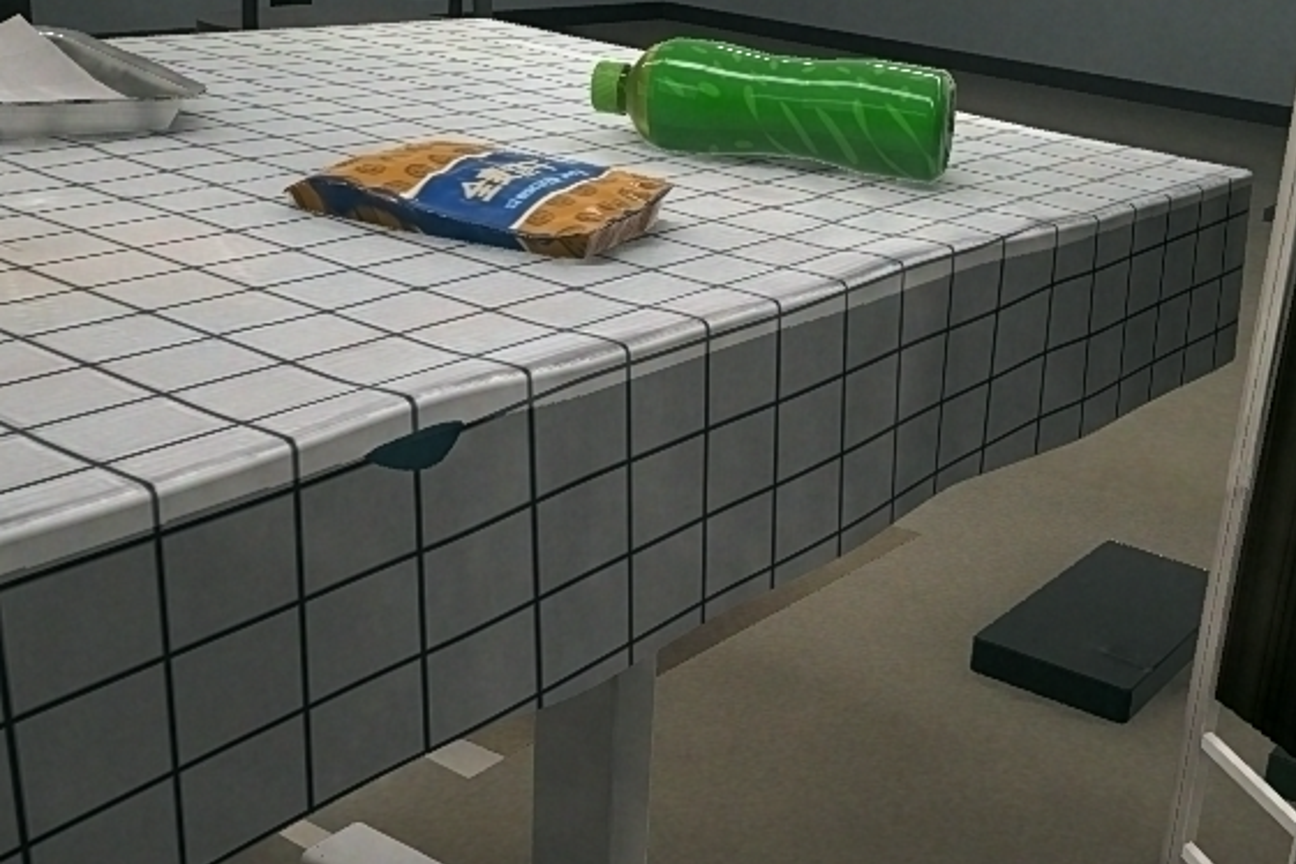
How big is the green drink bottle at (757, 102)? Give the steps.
Actual size ≈ 19.6 cm
Opposite edges: (619, 85), (953, 128)
Size in the image = √((953 - 619)² + (128 - 85)²) = 337 px
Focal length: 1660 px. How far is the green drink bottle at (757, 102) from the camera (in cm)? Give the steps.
Distance = focal length × actual size / size in the image = 1660 × 19.6 / 337 = 96.5 cm
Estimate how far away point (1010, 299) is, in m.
0.854
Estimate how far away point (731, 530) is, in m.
0.689
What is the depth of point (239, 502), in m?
0.482
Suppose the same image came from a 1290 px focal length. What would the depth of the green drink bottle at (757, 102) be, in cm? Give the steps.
Distance = focal length × actual size / size in the image = 1290 × 19.6 / 337 = 75.0 cm
